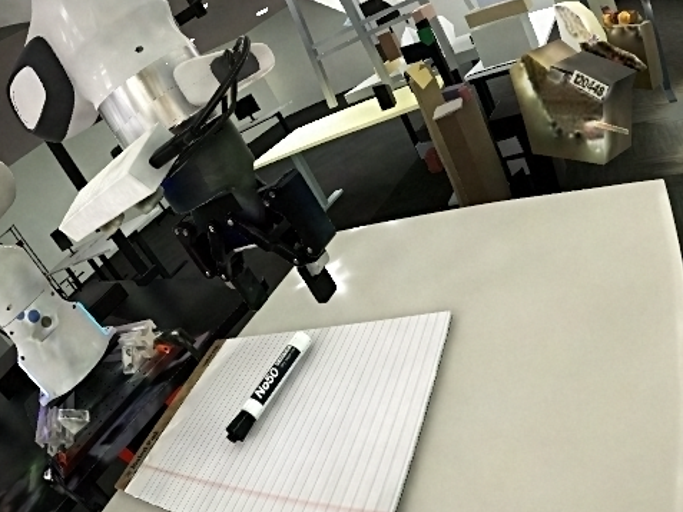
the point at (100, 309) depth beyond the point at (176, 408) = 57 centimeters
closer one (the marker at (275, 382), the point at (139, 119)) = The point at (139, 119)
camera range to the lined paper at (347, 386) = 34 centimeters
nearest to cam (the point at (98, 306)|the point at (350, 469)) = The point at (350, 469)
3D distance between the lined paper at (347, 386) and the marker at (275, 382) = 7 centimeters
